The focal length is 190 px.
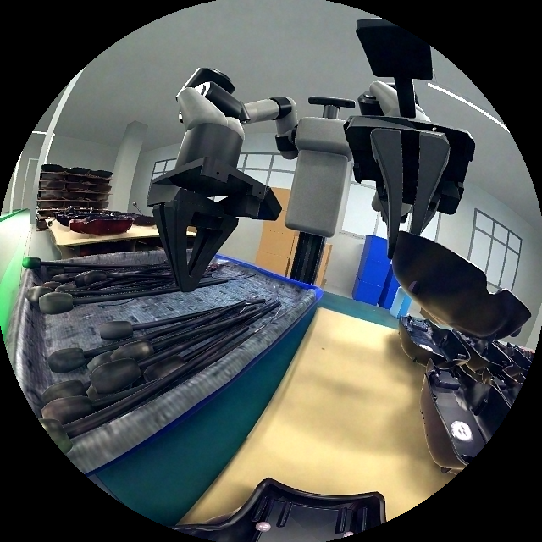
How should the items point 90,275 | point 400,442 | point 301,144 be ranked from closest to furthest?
point 400,442 → point 90,275 → point 301,144

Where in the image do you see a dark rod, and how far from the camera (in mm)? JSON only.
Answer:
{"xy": [111, 333], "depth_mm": 95}

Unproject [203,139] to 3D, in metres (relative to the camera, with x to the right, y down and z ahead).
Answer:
(-0.053, -0.104, 0.119)

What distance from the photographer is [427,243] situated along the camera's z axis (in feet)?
0.179

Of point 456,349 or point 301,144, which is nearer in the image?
point 456,349

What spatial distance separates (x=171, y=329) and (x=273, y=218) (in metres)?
0.163

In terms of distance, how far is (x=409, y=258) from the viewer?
6.6 cm

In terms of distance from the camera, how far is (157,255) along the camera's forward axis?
0.269 meters

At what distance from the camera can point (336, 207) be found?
53.8cm

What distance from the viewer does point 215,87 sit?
121 millimetres

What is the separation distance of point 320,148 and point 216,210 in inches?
21.19

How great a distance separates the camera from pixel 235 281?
301 millimetres

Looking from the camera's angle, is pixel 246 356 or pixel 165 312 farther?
pixel 165 312

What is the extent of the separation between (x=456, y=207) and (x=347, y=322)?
0.599 feet

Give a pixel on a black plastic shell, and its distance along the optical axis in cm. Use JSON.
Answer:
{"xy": [439, 390], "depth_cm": 9.1}

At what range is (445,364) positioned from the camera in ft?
0.359

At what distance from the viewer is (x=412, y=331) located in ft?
0.662

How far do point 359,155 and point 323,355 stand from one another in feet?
0.585

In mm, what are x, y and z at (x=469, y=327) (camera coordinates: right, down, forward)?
(84, 24, 46)
